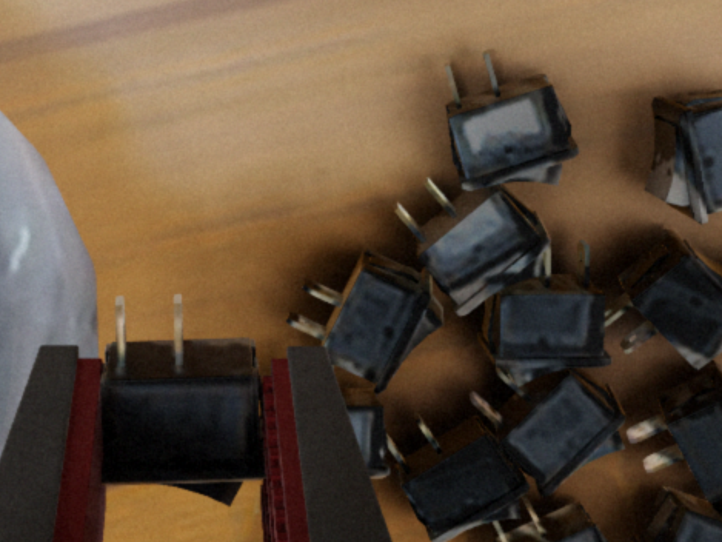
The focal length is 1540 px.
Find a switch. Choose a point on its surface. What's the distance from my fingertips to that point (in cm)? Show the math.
Where the fingertips would meet: at (182, 443), depth ≈ 18.8 cm
Switch: at (170, 418), depth ≈ 18.2 cm
Ahead = object depth - fingertip depth = 18.2 - 18.8 = -0.6 cm
Right of the fingertips ≈ -0.1 cm
Down from the fingertips ≈ -0.4 cm
Distance = sqrt(ahead^2 + right^2 + down^2) = sqrt((-0.6)^2 + (-0.1)^2 + (-0.4)^2) = 0.7 cm
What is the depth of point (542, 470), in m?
0.281
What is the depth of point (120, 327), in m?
0.184
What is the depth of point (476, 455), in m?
0.281
